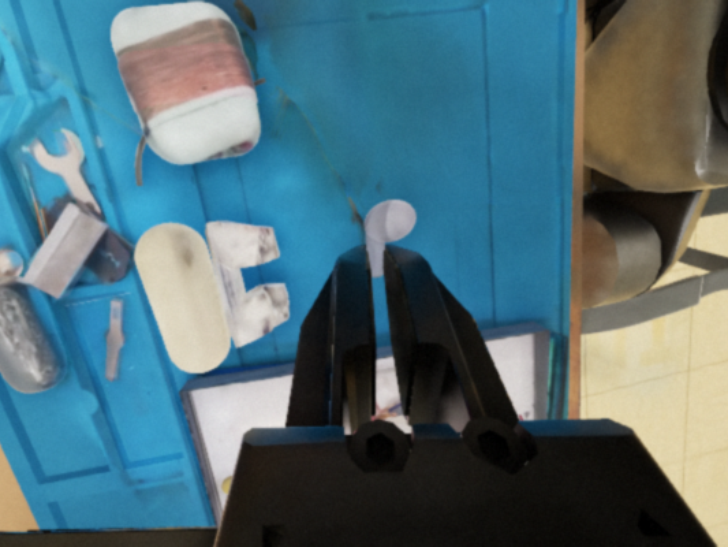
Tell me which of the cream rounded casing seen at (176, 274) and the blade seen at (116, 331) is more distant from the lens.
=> The blade.
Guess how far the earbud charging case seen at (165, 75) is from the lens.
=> 10.7 cm.
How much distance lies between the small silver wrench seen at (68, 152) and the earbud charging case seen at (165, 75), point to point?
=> 6.0 cm.
